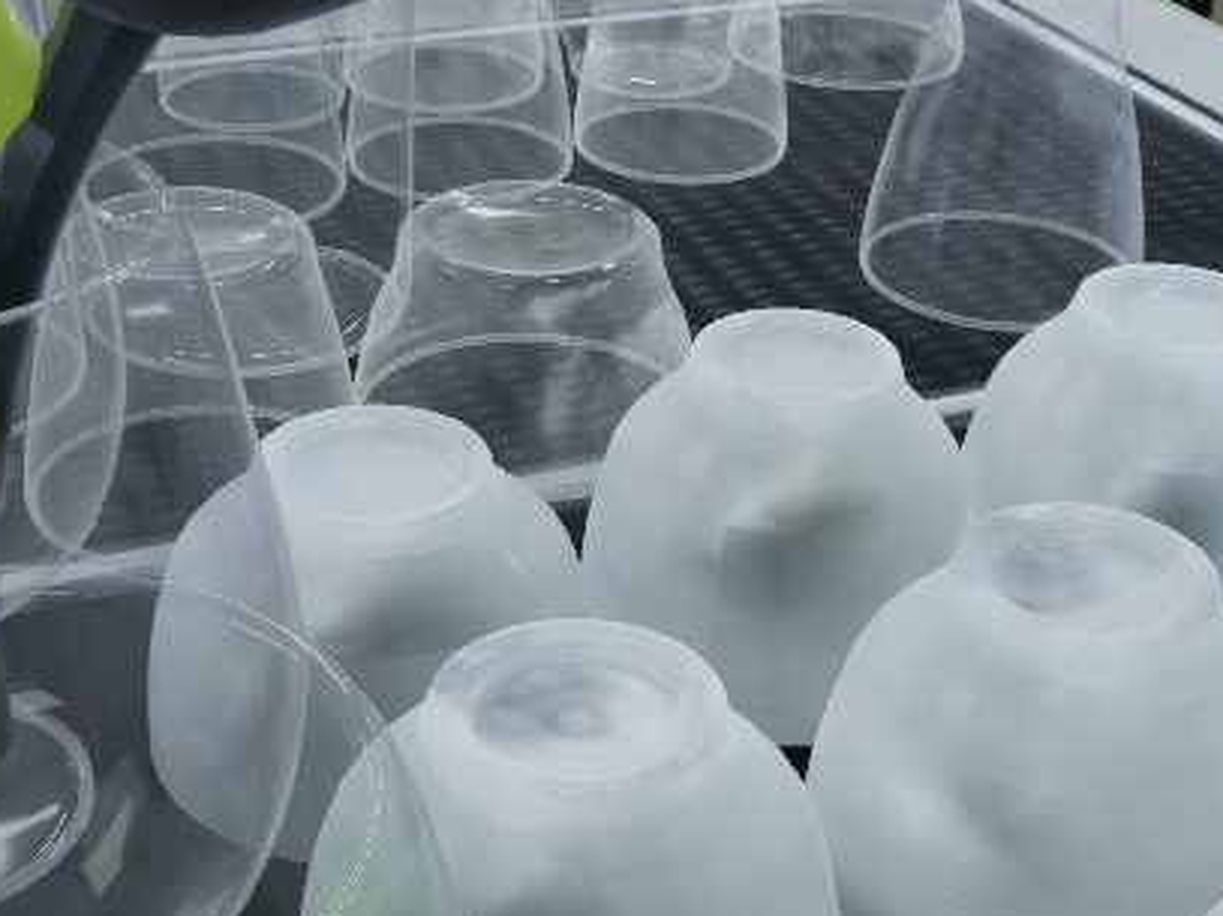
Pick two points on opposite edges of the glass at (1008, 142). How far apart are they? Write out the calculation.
True size ≈ 6.1 cm
Opposite edges: (887, 142), (1138, 142)
Apparent size = 1138 - 887 = 251 px
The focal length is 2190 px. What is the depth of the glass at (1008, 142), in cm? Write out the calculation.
Depth = focal length · true size / apparent size = 2190 · 6.1 / 251 = 53.2 cm
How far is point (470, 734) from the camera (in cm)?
28.1
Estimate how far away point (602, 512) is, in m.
0.392
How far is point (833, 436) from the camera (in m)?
0.373
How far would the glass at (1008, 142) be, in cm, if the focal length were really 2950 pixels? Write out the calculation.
Depth = focal length · true size / apparent size = 2950 · 6.1 / 251 = 71.7 cm
